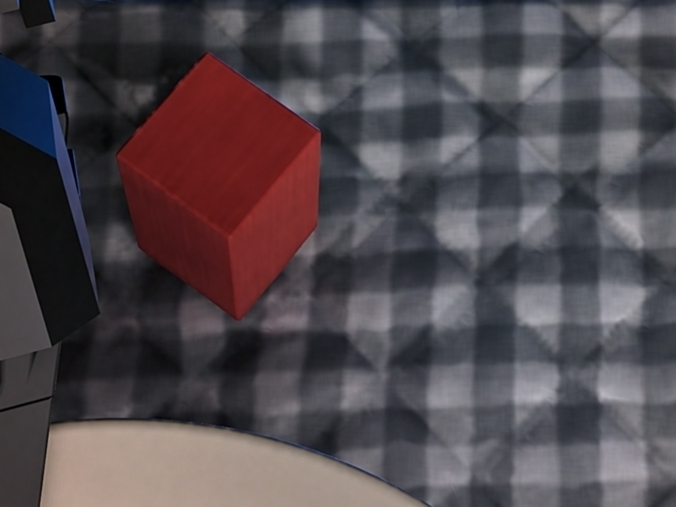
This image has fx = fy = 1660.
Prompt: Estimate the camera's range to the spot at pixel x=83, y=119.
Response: About 421 millimetres.

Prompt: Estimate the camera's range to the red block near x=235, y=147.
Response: About 358 millimetres.

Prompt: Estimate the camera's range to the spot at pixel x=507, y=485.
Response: About 392 millimetres.

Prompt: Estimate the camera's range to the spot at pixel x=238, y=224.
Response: About 352 millimetres.

